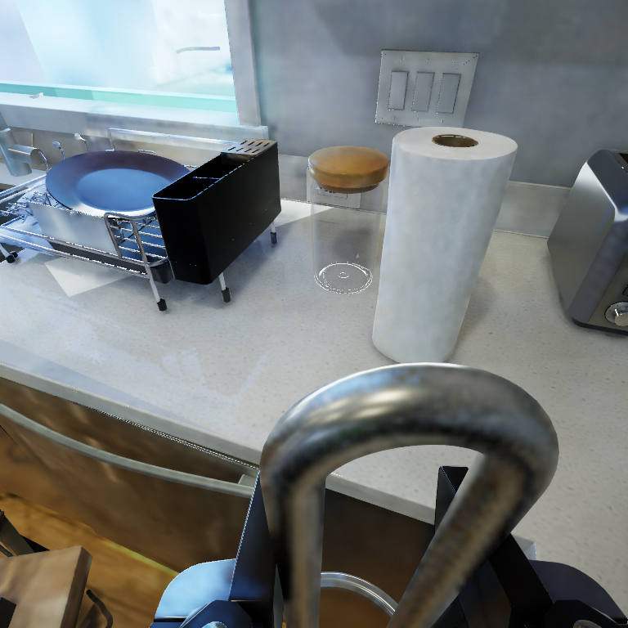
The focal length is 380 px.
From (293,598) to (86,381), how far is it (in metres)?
0.529

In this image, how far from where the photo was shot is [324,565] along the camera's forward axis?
642mm

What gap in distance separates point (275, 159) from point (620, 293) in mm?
570

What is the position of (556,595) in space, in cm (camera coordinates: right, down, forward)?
(4.1, 4.7, 6.4)

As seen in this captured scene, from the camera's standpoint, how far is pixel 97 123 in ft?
3.185

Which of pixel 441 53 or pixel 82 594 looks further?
pixel 441 53

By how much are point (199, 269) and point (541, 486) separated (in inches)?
21.08

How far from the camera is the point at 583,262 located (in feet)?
1.837

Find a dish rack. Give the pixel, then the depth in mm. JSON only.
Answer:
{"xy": [78, 231], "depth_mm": 576}

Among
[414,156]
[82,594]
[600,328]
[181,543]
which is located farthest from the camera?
[181,543]

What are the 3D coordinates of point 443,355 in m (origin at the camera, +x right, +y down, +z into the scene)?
(0.177, 0.056, 0.520)

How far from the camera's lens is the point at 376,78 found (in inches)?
28.71

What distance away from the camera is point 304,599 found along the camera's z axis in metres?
0.076

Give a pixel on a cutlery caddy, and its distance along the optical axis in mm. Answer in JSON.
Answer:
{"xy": [189, 225], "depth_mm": 497}

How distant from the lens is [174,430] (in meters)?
0.477

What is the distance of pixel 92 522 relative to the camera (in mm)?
1011

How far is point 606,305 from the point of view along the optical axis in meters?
0.539

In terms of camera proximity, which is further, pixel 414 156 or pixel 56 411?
pixel 56 411

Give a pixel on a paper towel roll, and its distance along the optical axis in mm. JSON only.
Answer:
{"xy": [429, 166], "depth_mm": 356}

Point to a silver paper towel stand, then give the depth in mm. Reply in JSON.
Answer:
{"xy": [497, 483], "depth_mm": 49}

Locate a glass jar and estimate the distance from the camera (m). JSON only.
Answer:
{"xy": [343, 271], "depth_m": 0.618}

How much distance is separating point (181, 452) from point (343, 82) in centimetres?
72.6
